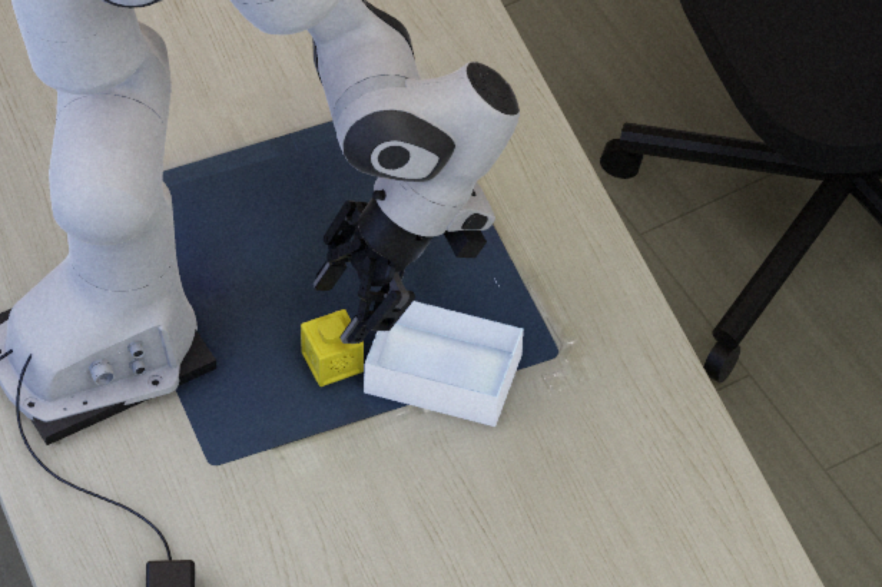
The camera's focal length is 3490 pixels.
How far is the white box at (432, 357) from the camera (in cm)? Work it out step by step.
True size ≈ 15.3 cm
Edge pixels: (373, 342), (512, 378)
Size in pixels = √((512 − 373)² + (378 − 342)²) = 144 px
Depth = focal length × true size / size in pixels = 3490 × 15.3 / 144 = 370.8 cm
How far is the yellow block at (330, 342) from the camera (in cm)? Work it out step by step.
True size ≈ 7.2 cm
Edge pixels: (321, 316), (343, 379)
Size in pixels = √((343 − 321)² + (379 − 316)²) = 67 px
Depth = focal length × true size / size in pixels = 3490 × 7.2 / 67 = 375.0 cm
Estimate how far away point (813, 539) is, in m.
4.480
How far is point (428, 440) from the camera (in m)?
3.672
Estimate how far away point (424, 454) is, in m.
3.662
